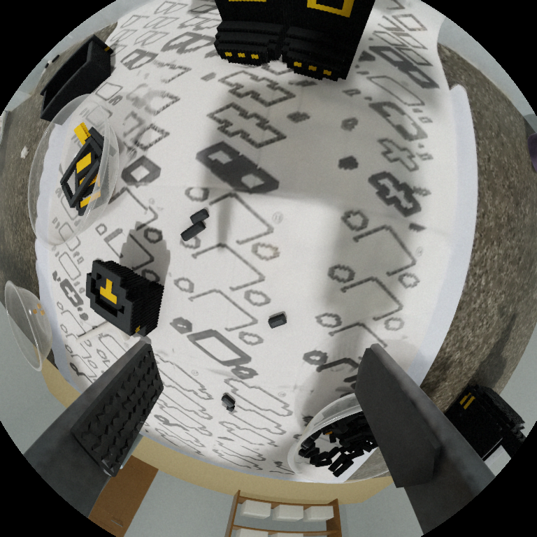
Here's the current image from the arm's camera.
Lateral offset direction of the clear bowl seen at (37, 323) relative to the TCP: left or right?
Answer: left
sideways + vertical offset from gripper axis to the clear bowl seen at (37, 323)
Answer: left by 33.4 centimetres and down by 5.7 centimetres
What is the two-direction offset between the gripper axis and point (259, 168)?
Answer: left by 0.2 centimetres and up by 10.0 centimetres
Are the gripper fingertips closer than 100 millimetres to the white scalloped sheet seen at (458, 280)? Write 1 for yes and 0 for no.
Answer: 0
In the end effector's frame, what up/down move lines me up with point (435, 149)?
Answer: up by 13.7 centimetres
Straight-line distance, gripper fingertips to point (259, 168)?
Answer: 14.0 centimetres
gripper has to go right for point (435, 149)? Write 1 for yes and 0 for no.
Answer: 1
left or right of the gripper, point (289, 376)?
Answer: right
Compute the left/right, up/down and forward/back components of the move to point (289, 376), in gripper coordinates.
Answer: right by 2.4 centimetres, down by 7.9 centimetres and forward by 9.1 centimetres
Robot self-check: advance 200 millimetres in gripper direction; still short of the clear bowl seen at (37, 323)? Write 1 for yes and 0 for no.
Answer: 0
